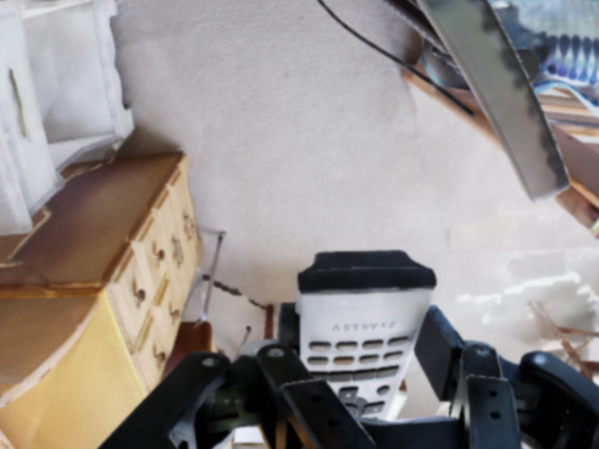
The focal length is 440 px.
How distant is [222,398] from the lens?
0.362ft

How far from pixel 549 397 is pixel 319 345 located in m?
0.084

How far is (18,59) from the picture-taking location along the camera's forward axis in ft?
2.376

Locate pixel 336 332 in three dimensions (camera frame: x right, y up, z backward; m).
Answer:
(0.013, -0.039, -0.155)

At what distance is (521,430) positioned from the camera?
11.5 centimetres

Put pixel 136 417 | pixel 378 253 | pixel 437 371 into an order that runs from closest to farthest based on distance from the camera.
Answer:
pixel 136 417, pixel 437 371, pixel 378 253

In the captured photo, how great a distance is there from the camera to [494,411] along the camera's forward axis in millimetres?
86

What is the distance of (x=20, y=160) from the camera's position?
74.8 cm

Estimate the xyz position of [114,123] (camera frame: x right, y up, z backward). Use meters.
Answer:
(-0.553, 0.310, -1.217)

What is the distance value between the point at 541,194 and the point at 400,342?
18.1cm

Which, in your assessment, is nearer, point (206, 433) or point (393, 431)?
point (393, 431)

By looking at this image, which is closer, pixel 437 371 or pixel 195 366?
pixel 195 366

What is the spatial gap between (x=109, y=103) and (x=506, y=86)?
1216mm

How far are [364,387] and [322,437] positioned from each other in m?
0.105

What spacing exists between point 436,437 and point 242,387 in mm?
53

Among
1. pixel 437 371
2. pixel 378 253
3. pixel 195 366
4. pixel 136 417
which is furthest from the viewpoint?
pixel 378 253

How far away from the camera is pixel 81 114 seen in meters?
1.201

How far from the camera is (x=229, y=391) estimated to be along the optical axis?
0.111 metres

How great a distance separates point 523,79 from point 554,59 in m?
0.501

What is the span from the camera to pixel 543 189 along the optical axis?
0.879ft

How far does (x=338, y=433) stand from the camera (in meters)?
0.080

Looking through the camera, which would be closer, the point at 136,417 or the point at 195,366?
the point at 136,417

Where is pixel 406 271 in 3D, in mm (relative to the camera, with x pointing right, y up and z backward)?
(38, -16, -153)
